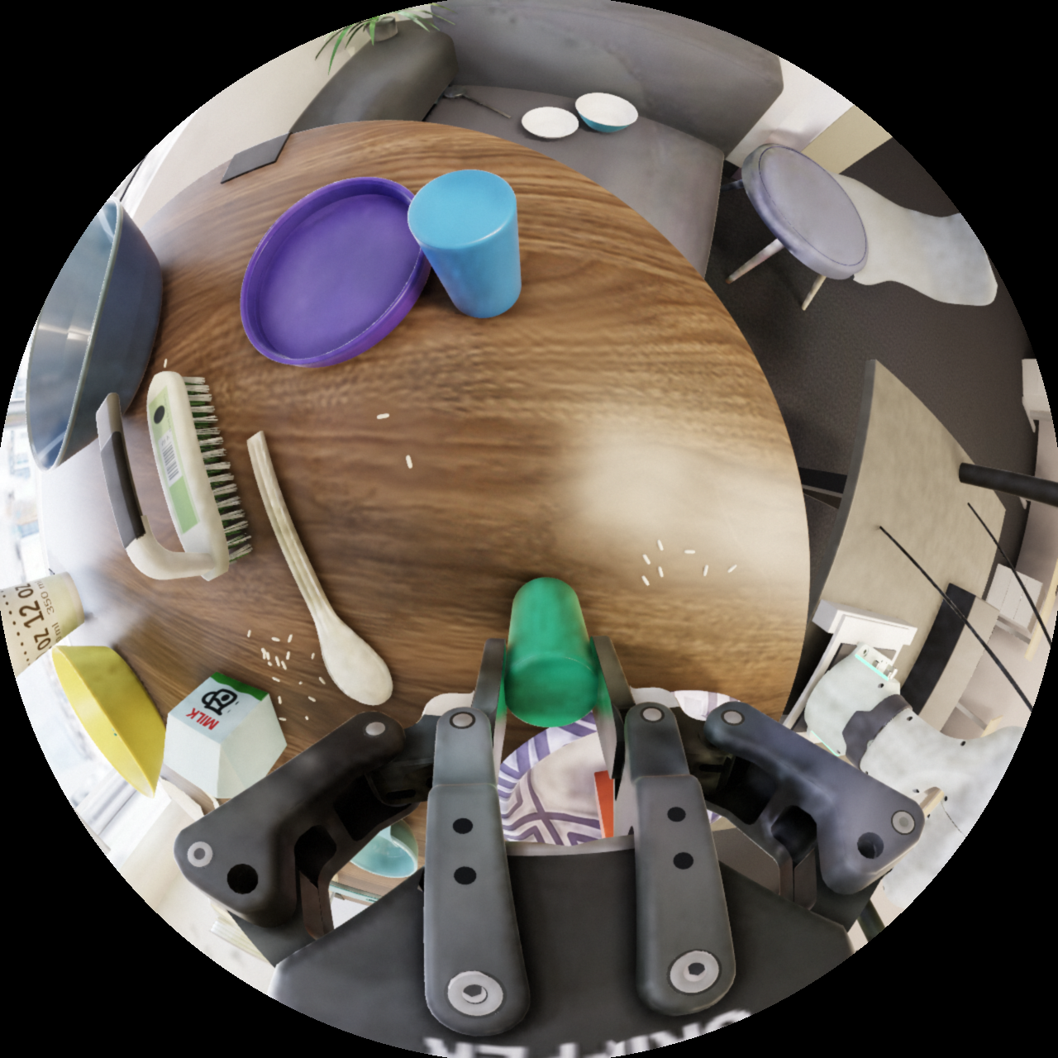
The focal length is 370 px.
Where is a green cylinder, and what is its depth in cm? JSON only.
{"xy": [539, 630], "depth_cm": 11.0}
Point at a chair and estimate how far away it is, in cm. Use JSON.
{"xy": [776, 195], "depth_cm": 56.1}
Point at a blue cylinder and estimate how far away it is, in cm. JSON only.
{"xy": [475, 251], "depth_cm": 7.6}
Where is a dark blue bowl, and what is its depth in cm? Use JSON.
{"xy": [136, 384], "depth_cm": 11.9}
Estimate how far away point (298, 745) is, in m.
0.187
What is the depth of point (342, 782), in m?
0.053
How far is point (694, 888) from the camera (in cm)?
2.9
